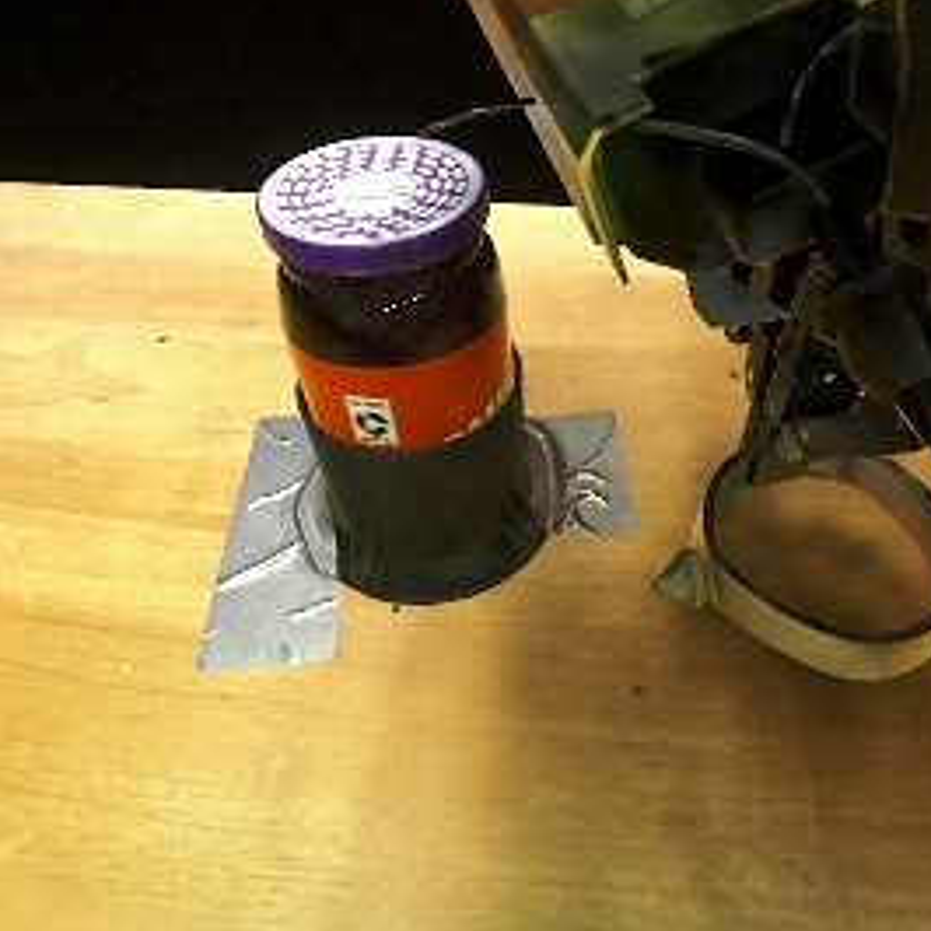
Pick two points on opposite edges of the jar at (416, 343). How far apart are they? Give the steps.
Physical size: about 6.6 cm
Opposite edges: (294, 362), (510, 329)
Size in pixels = sqrt((510 - 294)^2 + (362 - 329)^2) = 219 px
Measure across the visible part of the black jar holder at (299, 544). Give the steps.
Physical size: about 16.8 cm
Opposite edges: (227, 536), (625, 465)
Size in pixels = sqrt((625 - 227)^2 + (536 - 465)^2) = 404 px
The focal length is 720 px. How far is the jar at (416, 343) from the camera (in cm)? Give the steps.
Depth = focal length * physical size / size in pixels = 720 * 6.6 / 219 = 21.7 cm
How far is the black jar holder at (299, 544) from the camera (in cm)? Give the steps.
Depth = focal length * physical size / size in pixels = 720 * 16.8 / 404 = 29.9 cm
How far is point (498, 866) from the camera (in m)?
0.211
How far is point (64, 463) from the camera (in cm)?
31.8
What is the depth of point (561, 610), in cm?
26.6
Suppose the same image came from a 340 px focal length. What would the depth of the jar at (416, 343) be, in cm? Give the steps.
Depth = focal length * physical size / size in pixels = 340 * 6.6 / 219 = 10.2 cm
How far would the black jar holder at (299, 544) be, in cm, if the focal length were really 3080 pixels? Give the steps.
Depth = focal length * physical size / size in pixels = 3080 * 16.8 / 404 = 128.1 cm
